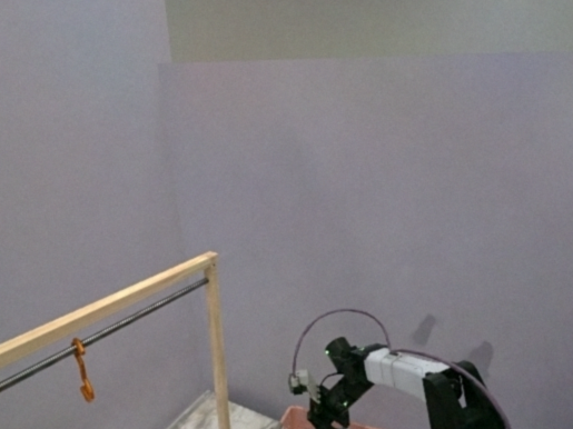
the wooden rack at <105, 307> distance from point <41, 345>:
8.4 cm
point <219, 327> depth from viewpoint:
75.8 cm
distance camera to the wooden rack at <105, 307>:
55.8 cm
